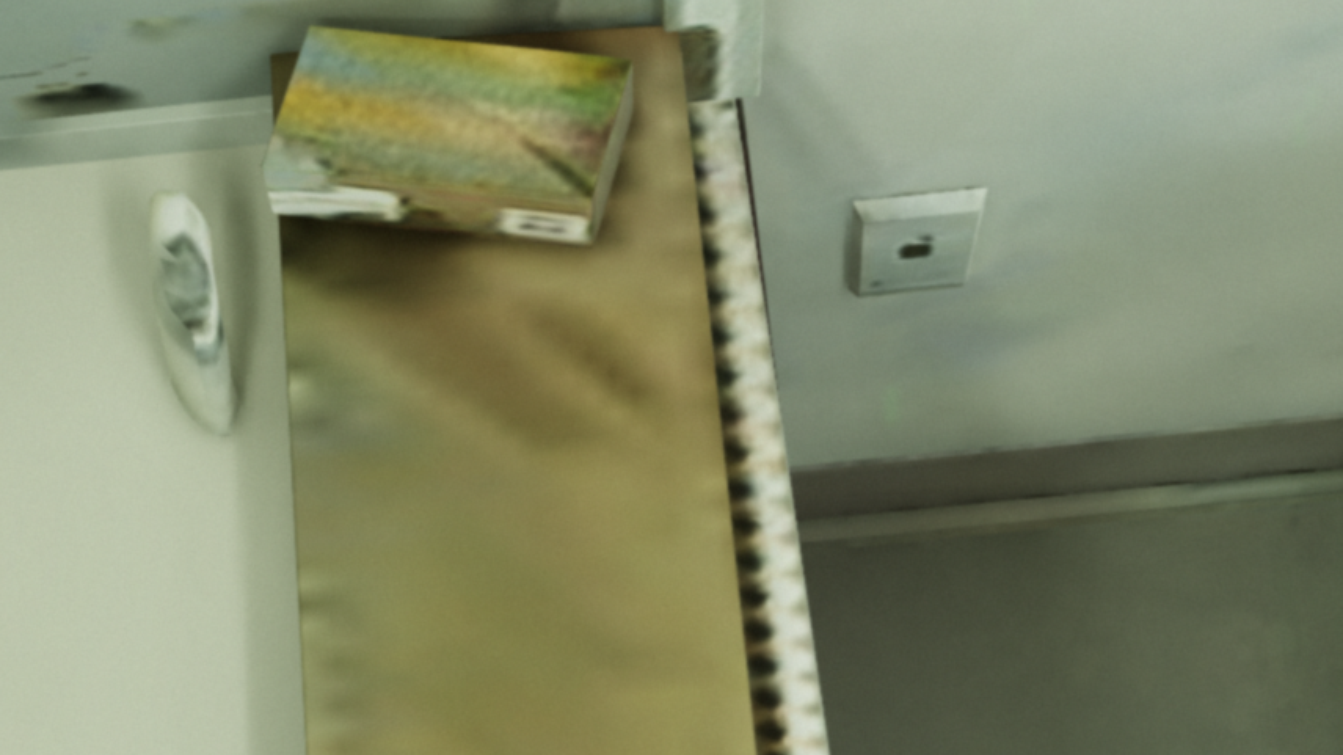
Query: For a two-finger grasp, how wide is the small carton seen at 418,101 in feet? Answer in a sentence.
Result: It's about 0.3 feet across.
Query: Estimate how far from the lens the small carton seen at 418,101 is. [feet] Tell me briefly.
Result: About 5.3 feet from the camera.
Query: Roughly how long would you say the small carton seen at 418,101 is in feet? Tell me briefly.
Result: About 0.5 feet, I think.
